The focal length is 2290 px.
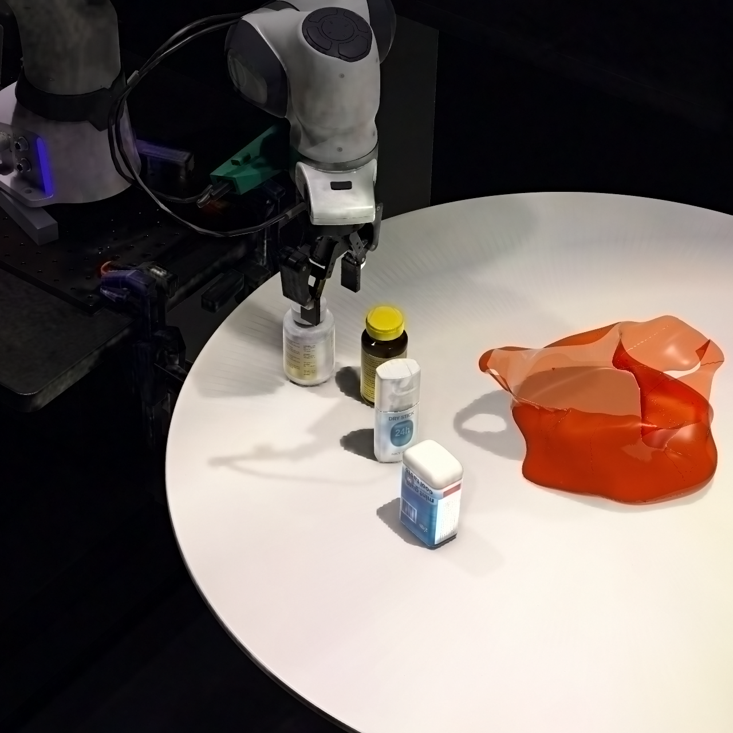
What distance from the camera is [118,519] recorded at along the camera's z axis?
3479mm

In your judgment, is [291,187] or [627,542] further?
[291,187]

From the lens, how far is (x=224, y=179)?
2302mm

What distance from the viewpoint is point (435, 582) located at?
2.275m

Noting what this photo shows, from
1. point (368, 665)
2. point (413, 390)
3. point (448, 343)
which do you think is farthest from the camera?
point (448, 343)

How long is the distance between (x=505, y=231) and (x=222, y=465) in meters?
0.509

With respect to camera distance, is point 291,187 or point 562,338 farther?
point 291,187

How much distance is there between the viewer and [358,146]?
2.241 meters

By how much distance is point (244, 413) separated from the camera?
245.6 cm

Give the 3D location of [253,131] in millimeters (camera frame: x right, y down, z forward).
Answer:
(-142, -295, 2880)

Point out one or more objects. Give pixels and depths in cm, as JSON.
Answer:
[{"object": "orange plastic bag", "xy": [629, 408], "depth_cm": 246.7}, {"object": "deodorant container", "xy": [395, 430], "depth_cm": 237.0}]

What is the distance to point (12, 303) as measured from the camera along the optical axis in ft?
8.525

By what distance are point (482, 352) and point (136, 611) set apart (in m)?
1.124

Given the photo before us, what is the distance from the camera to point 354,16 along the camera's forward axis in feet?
7.213

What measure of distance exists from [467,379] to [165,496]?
4.767 ft

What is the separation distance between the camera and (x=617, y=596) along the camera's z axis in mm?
2263

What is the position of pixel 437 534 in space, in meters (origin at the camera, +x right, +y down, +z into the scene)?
(0.071, 0.168, 2.295)

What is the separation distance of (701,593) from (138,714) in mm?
1439
